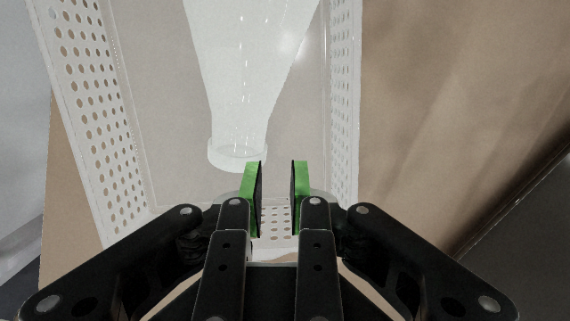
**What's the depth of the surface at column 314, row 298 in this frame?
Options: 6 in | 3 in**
3 in

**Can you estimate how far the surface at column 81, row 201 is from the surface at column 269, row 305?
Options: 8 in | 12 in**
12 in

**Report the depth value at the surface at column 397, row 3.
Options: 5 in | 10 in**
10 in

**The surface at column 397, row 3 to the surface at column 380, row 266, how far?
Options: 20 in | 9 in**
9 in

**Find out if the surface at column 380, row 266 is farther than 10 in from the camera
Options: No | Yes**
No

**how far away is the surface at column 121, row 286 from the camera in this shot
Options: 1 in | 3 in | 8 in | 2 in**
3 in

